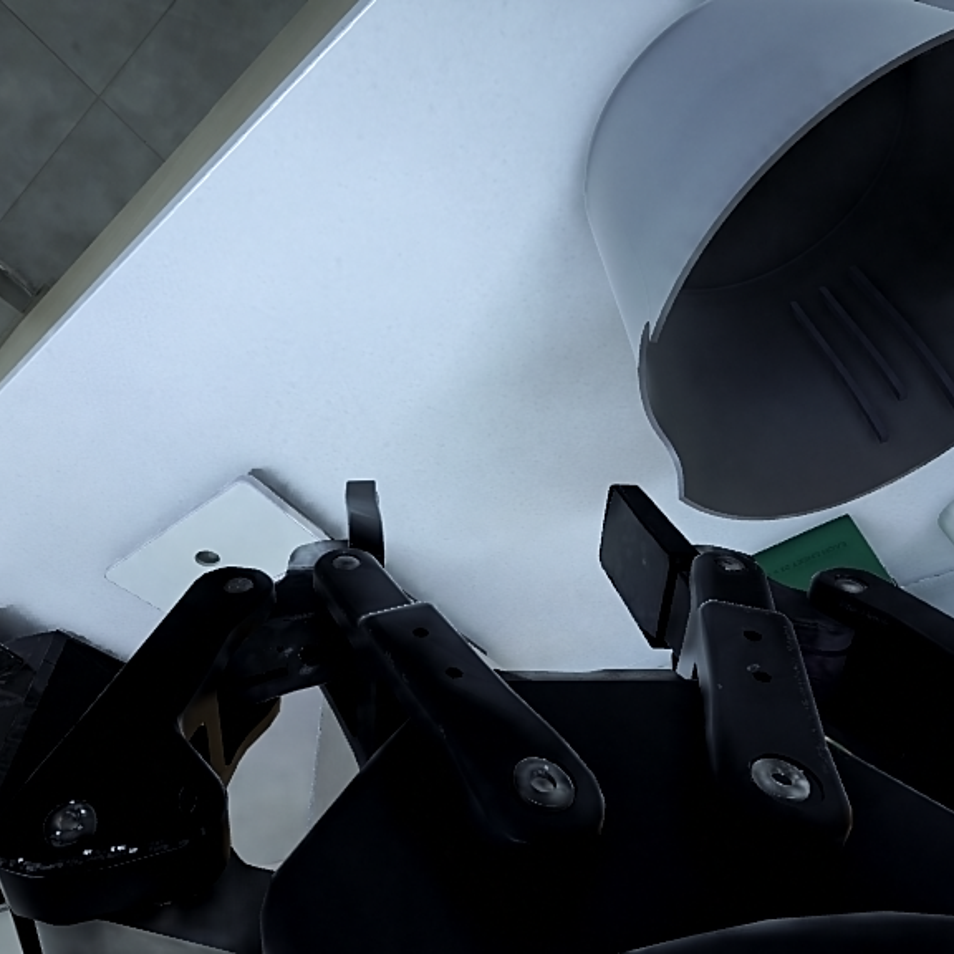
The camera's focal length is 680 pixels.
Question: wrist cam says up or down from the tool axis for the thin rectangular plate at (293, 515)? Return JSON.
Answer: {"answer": "down"}

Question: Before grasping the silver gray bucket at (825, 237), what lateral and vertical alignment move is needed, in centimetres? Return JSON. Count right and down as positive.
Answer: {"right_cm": 21.2, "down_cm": -5.8}

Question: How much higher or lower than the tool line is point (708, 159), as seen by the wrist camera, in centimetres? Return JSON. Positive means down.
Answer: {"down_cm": -8.6}

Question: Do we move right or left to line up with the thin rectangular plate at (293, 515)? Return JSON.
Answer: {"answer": "left"}

